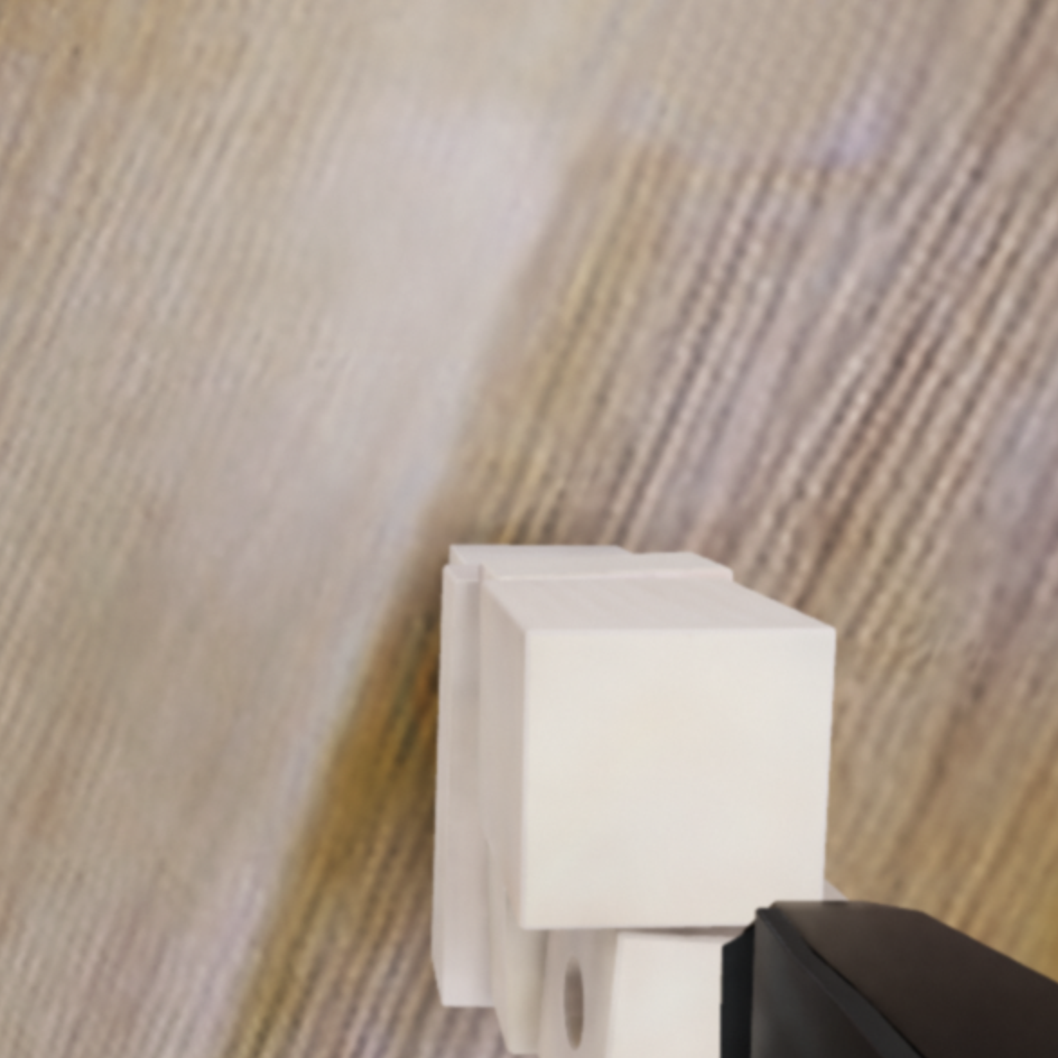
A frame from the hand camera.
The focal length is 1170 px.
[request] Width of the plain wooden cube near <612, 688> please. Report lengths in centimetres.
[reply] 3.8
